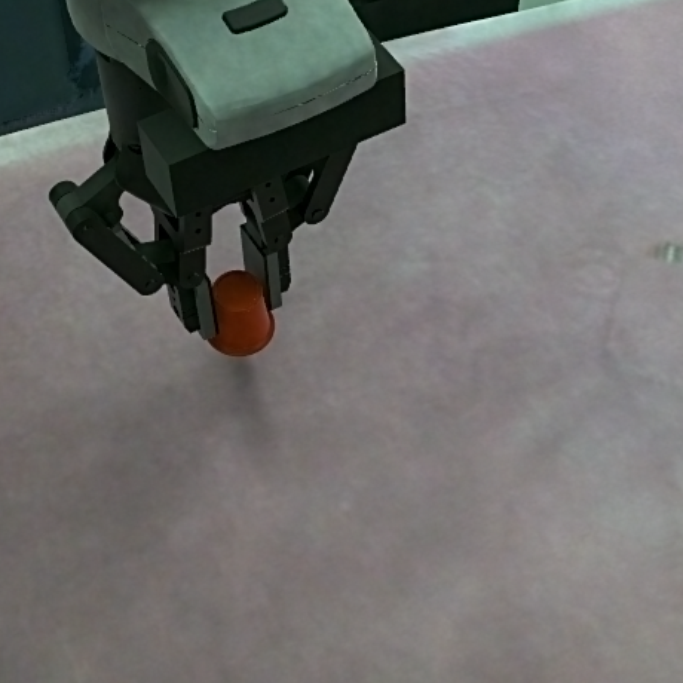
Query: How far would I have to move to get from the surface at x=352, y=594 to the surface at x=20, y=287 in a straight line? Reply in plain English.
Result: Best guess: 21.5cm.
Query: Length of the straight line joining the surface at x=345, y=613 and the surface at x=409, y=52? Reply in plain English.
Result: It's about 30.7cm.
Query: Distance, the surface at x=21, y=441 to the surface at x=636, y=239? Reply in plain English.
Result: That's roughly 29.9cm.
Query: distance camera the surface at x=20, y=287
Reply in plain English.
Result: Roughly 81.7cm.
Query: What depth would a depth sensor at the camera report for the surface at x=409, y=52? Reply in plain English.
Result: Its depth is about 89.6cm.
Query: How far back from the lens is the surface at x=636, y=239? Reply in plain English.
Result: It's about 83.7cm away.
Query: Along the viewing direction, how far away is the surface at x=345, y=613? Reply in plain English.
Result: Looks like 73.4cm.
